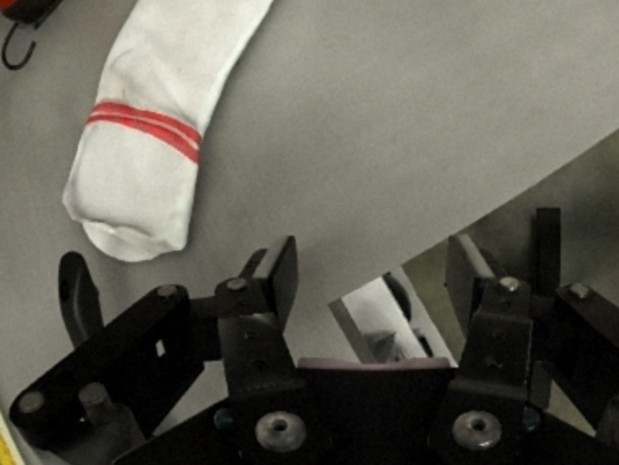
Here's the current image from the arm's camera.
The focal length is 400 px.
**I need to know which of the white towel at (174, 21) and the surface at (429, 77) is closer to the gripper fingertips.**
The surface at (429, 77).

**Gripper needs to go left or right to reach the surface at (236, 30)?**
Left.

**Should the hand be moved left or right to match up with the surface at (351, 181)?**
Left.

**Tell me how much farther the gripper must advance to line up with the surface at (236, 30). [cm] A rough figure will do.**
~17 centimeters.

**Distance from the jaw tips to the surface at (351, 181) along the approach axis, in cm? A rough figure will do.**
~12 centimeters.

